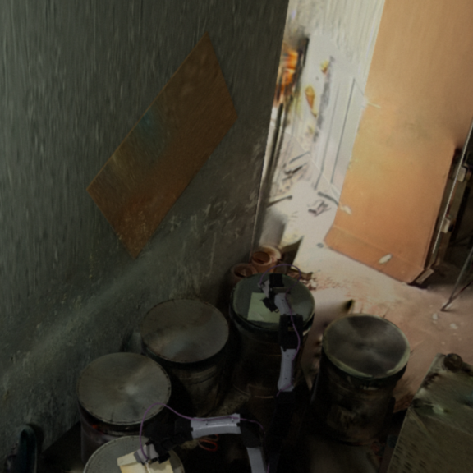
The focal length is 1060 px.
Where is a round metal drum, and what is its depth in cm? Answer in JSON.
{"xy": [173, 328], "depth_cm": 462.8}
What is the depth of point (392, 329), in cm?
474.9
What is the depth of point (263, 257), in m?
5.967
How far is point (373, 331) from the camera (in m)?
4.739
